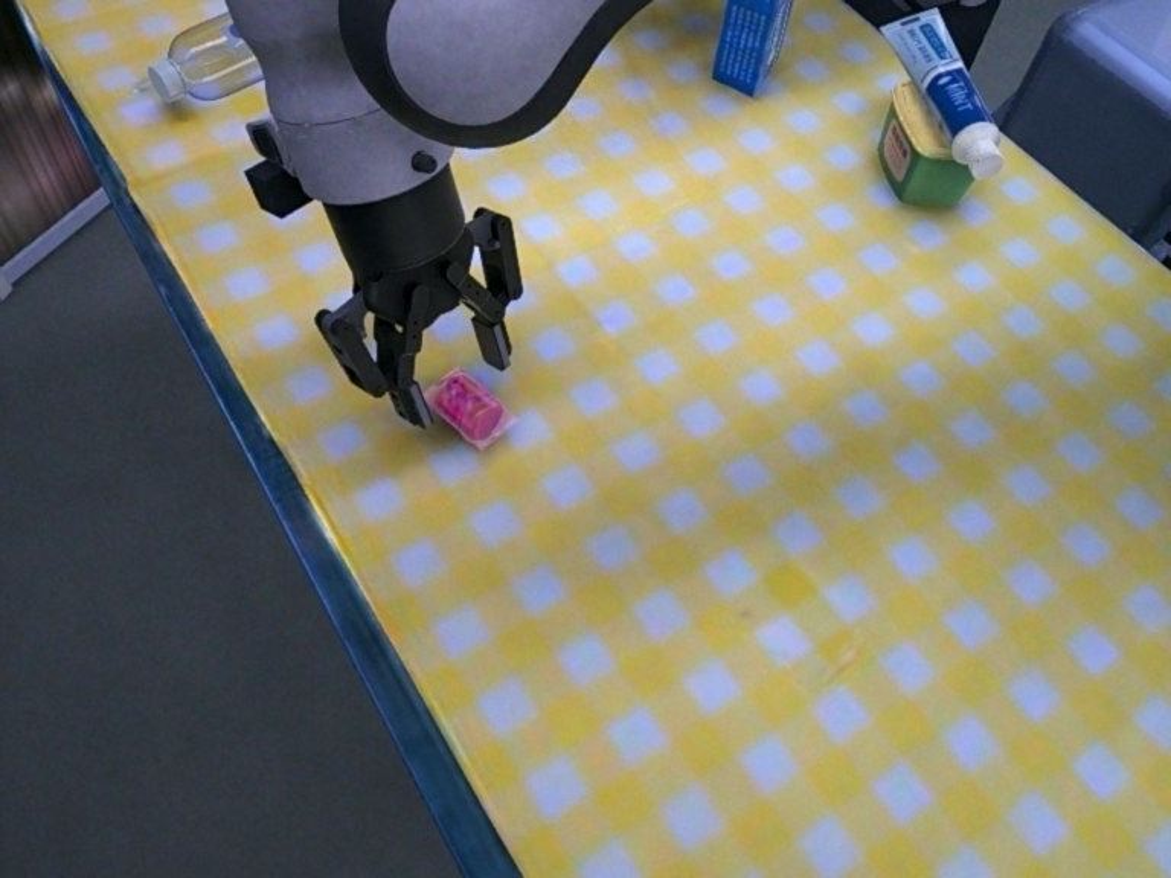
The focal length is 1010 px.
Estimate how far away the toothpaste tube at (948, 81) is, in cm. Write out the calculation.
Physical size ≈ 3.9 cm
Opposite edges: (921, 97), (966, 71)
Size in the image = √((966 - 921)² + (97 - 71)²) = 52 px
Distance = focal length · physical size / size in the image = 1010 · 3.9 / 52 = 75.8 cm
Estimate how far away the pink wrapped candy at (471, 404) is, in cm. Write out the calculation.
Physical size ≈ 3.2 cm
Opposite edges: (452, 425), (486, 390)
Size in the image = √((486 - 452)² + (425 - 390)²) = 49 px
Distance = focal length · physical size / size in the image = 1010 · 3.2 / 49 = 66.0 cm
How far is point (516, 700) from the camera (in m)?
0.589
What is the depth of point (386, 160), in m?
0.520
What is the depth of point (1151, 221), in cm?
99.4
